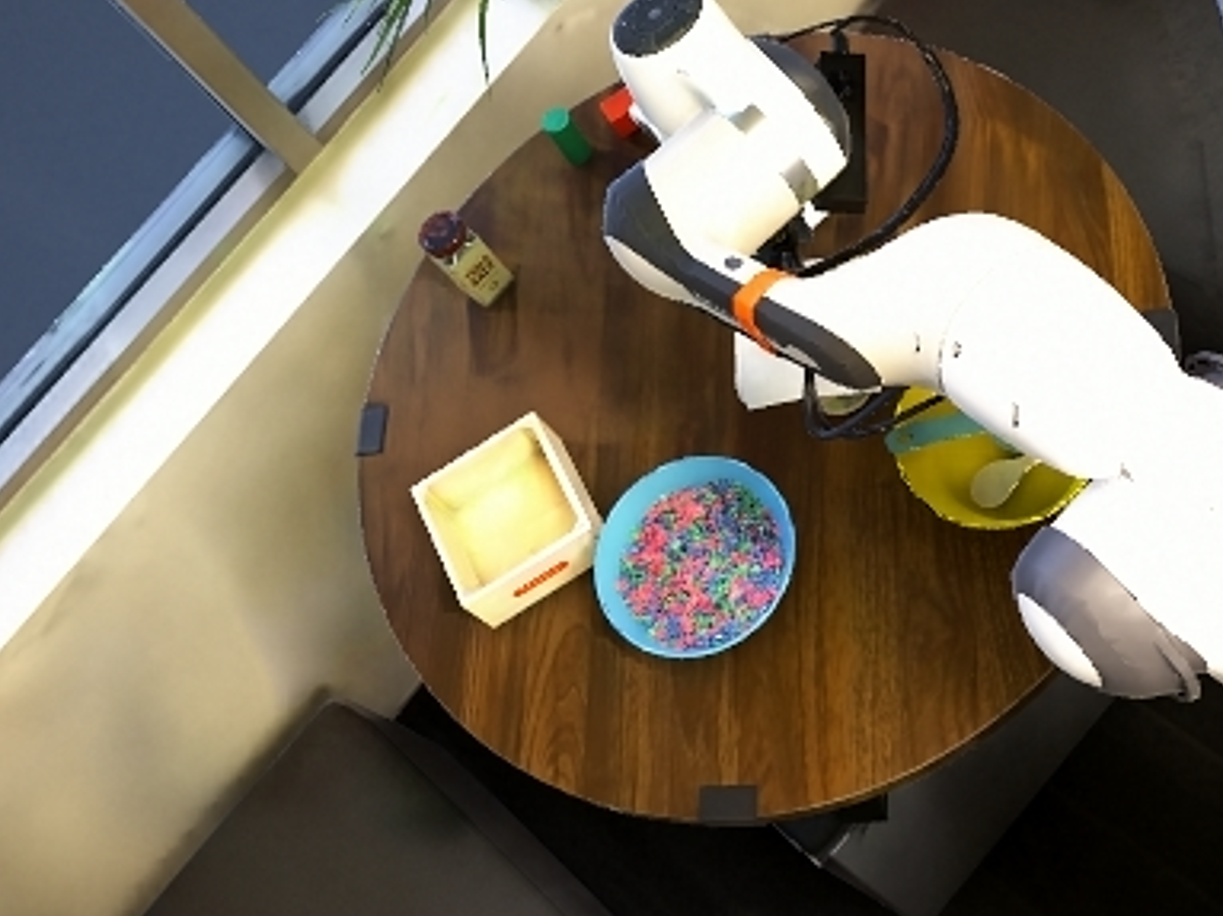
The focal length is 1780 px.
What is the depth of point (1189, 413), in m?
0.98
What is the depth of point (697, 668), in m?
1.50
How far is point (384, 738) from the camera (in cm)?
229.7
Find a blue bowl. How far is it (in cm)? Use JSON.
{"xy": [713, 467], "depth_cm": 151.6}
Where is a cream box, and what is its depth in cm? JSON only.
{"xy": [509, 502], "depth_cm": 162.2}
